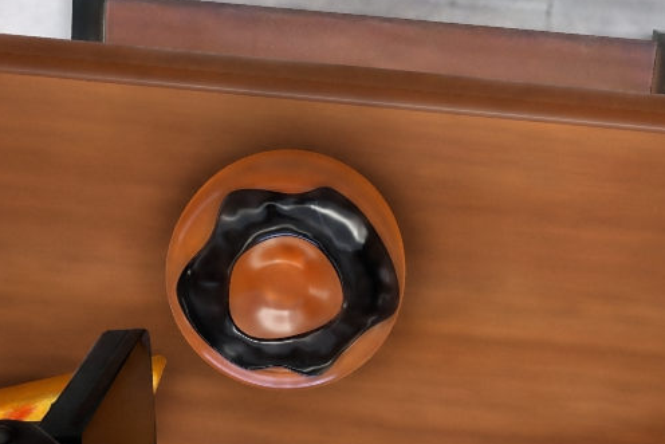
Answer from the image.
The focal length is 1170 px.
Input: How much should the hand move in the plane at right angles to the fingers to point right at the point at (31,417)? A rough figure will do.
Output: left by 10 cm and down by 6 cm
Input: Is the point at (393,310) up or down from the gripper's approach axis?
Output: down
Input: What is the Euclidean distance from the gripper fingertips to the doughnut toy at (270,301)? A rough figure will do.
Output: 12 cm
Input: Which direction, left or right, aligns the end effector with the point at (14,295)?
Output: left
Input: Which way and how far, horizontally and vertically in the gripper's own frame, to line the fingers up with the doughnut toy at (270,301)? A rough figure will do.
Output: left by 4 cm and down by 3 cm
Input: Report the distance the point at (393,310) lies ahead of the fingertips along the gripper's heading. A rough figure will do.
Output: 11 cm
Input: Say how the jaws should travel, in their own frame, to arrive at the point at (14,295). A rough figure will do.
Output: left by 11 cm, down by 3 cm and forward by 13 cm
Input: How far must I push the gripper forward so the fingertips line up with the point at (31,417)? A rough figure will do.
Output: 12 cm
